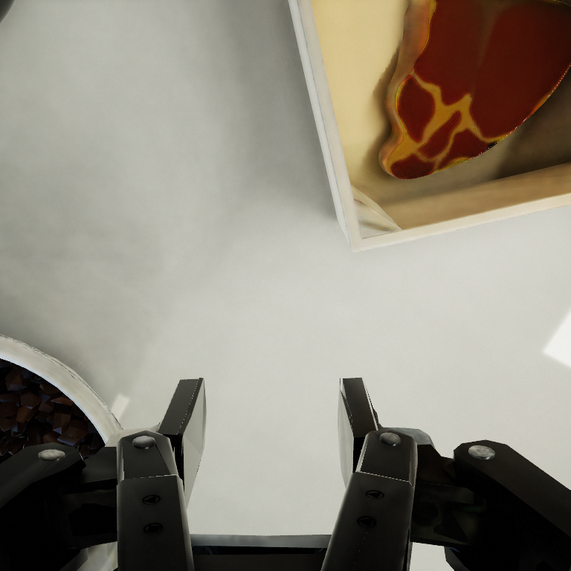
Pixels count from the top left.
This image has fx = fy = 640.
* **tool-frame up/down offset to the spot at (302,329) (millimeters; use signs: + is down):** 16
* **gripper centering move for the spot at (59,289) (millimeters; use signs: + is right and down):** (-102, -3)
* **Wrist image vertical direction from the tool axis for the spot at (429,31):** up
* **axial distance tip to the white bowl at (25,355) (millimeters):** 58
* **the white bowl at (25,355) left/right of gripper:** left
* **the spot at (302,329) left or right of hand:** right
